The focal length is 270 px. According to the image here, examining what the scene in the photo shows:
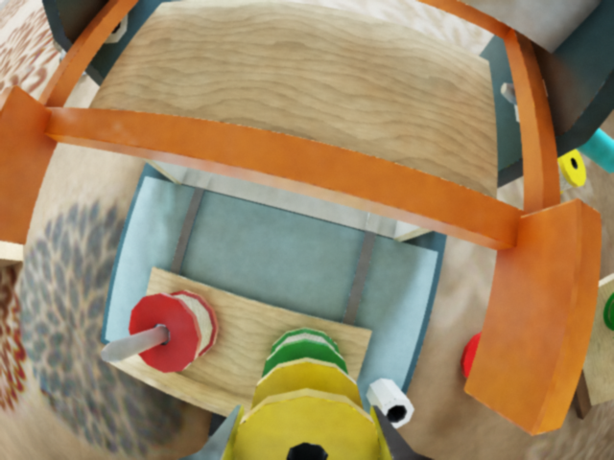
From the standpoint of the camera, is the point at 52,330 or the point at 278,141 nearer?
the point at 278,141

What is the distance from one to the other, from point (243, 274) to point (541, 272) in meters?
0.170

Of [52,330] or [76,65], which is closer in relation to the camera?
[76,65]

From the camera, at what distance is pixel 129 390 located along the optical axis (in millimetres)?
173

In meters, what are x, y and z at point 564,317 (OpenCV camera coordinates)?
(0.052, 0.018, 0.036)

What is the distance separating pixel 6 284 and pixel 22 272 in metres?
0.051

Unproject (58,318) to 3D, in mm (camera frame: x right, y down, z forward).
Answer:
(-247, 88, 181)

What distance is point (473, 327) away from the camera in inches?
7.32

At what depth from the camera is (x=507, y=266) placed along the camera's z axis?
61 mm

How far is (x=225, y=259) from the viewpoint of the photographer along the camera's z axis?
0.606 feet

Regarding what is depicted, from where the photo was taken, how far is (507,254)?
0.203ft

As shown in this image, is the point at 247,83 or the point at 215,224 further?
the point at 215,224

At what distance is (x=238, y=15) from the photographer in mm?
95

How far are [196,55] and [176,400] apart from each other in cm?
23.5

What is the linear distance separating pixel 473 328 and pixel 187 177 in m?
0.259

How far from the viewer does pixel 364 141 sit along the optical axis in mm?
85

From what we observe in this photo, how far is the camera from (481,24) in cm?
8.2

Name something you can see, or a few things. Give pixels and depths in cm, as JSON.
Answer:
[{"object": "red spool", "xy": [187, 310], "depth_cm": 13.5}]
